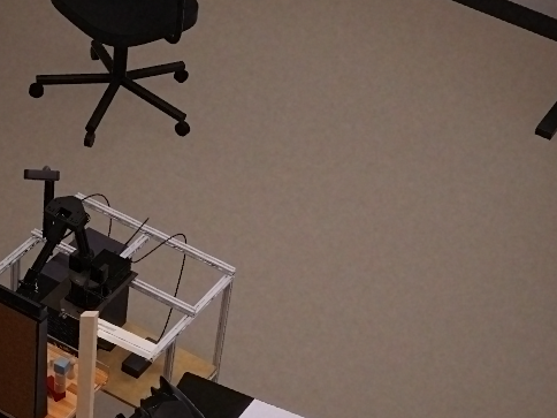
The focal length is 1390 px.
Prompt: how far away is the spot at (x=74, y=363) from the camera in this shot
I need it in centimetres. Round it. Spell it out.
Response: Three hundred forty-nine centimetres.

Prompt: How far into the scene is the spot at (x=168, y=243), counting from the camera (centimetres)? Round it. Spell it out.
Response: Three hundred ninety-nine centimetres.

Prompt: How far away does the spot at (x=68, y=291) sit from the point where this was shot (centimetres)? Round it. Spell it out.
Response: Three hundred seventy-four centimetres.

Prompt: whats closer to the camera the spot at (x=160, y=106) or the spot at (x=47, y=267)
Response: The spot at (x=47, y=267).

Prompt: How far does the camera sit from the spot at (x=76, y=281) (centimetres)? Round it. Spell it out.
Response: Three hundred sixty-three centimetres.

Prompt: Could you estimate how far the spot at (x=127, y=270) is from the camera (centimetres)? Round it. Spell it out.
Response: Three hundred seventy-eight centimetres.

